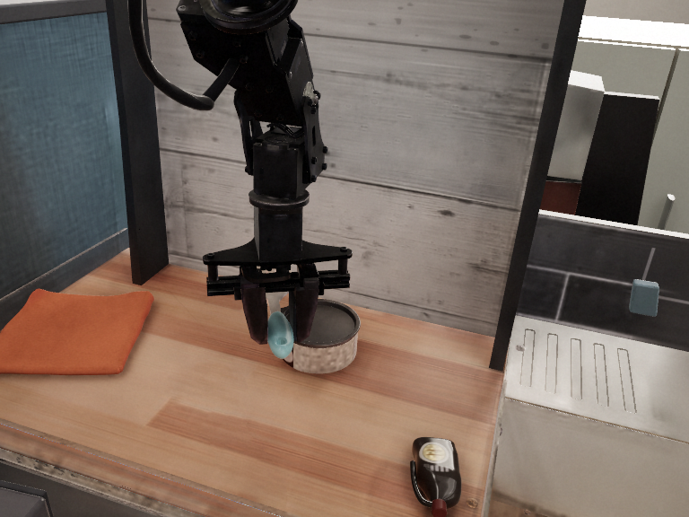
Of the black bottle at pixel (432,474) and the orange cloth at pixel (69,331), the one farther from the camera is the orange cloth.
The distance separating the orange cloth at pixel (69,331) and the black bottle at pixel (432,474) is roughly 31.4 centimeters.
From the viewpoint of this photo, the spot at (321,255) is 40.9 centimeters away.
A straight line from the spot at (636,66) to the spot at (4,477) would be 93.8 centimeters long.
